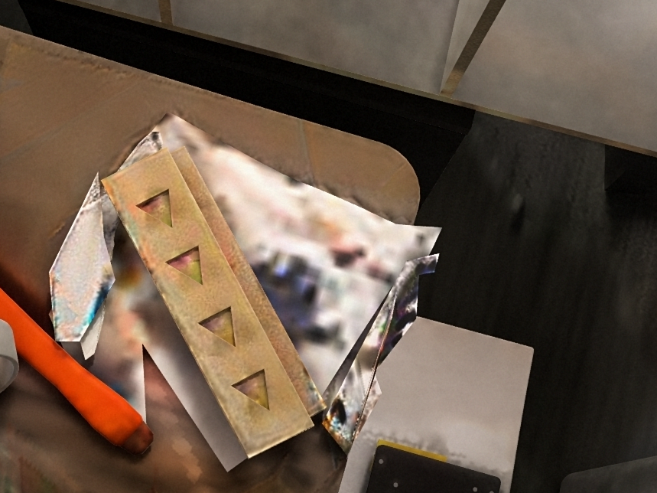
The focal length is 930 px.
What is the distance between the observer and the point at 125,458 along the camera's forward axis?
2.092ft

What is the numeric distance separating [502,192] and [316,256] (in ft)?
2.872

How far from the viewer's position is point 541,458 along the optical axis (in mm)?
1401

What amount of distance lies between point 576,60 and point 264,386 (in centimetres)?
58.1

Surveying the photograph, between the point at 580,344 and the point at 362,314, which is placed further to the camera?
the point at 580,344

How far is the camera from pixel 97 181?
2.166 ft

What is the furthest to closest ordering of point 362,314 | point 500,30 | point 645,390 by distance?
point 645,390 > point 500,30 > point 362,314

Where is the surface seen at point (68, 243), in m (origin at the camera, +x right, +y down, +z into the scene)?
(-0.180, -0.002, 0.646)

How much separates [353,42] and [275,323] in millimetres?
432

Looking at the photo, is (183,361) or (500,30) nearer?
(183,361)

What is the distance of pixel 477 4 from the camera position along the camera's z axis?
85.8 cm

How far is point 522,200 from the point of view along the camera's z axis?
4.936ft

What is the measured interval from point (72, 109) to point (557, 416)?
0.972 meters

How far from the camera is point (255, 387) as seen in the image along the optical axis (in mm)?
615

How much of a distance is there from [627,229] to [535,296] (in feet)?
0.648

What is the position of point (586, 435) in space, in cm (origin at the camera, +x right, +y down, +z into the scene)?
(39.1, 28.7, 141.6)

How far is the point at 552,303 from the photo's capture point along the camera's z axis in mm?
1465

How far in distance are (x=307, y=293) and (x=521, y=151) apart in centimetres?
93.2

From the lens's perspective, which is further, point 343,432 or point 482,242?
point 482,242

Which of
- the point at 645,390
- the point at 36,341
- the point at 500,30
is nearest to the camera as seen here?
the point at 36,341

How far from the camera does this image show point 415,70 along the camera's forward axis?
3.230 feet

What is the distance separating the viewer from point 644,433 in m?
1.426

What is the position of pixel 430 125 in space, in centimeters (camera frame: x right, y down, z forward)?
(11.0, -13.1, 100.3)
